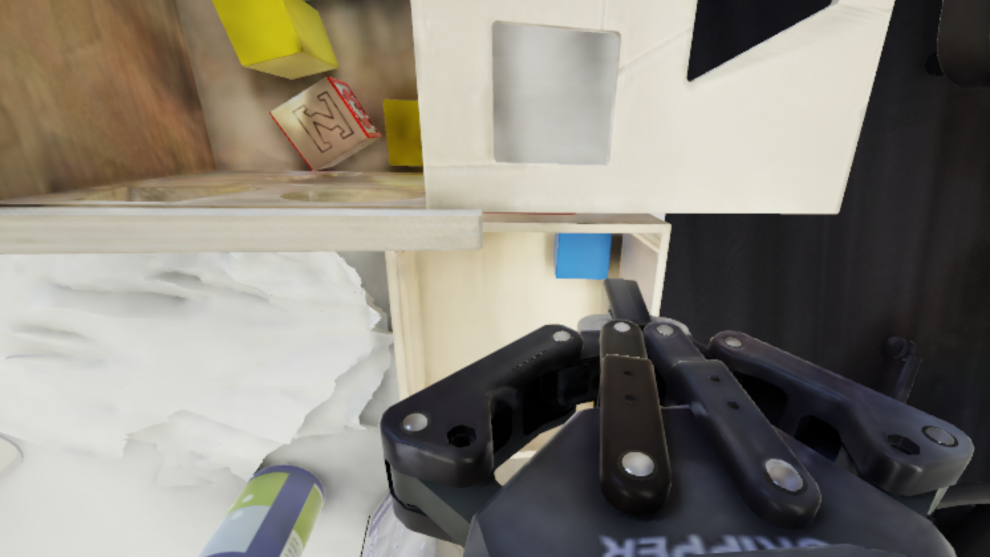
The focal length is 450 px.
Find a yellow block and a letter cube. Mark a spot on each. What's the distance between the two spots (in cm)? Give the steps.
Yellow block: pixel (278, 48), depth ≈ 17.0 cm
Letter cube: pixel (335, 123), depth ≈ 19.8 cm
Difference in the image plane ≈ 1.8 cm
Depth difference = 19.8 - 17.0 = 2.8 cm
Straight-line distance = √(difference in the image plane² + depth difference²) = √(1.8² + 2.8²) = 3.3 cm
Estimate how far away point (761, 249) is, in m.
1.127
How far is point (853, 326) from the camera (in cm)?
126.2
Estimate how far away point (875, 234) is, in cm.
116.0
